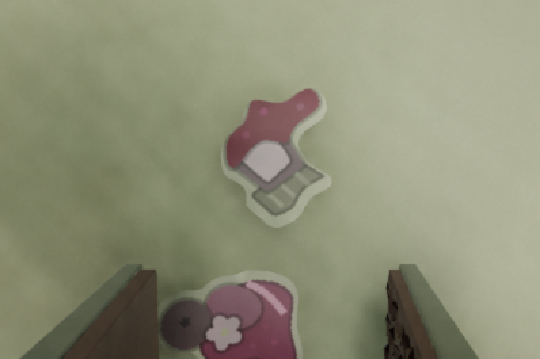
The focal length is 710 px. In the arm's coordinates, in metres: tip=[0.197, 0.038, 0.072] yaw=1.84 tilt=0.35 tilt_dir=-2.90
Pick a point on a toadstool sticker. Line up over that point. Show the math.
Toadstool sticker: at (267, 134)
Going straight down, the gripper lands at: (276, 316)
Error right in the image ≈ -0.003 m
Error up in the image ≈ 0.043 m
Image right, in the arm's axes = (cos(yaw), sin(yaw)) = (cos(1.84), sin(1.84)) = (-0.266, 0.964)
Image up, in the arm's axes = (-sin(yaw), cos(yaw)) = (-0.964, -0.266)
Move = error right × image right + error up × image up = -0.003 × (-0.266, 0.964) + 0.043 × (-0.964, -0.266) = (-0.041, -0.014) m
Target = tip + move = (0.197, 0.038) + (-0.041, -0.014) = (0.156, 0.024) m
Distance to move = √((-0.041)² + (-0.014)²) = 0.043 m
Already lined up (within 0.02 m)? 0.043 ≥ 0.02, so no
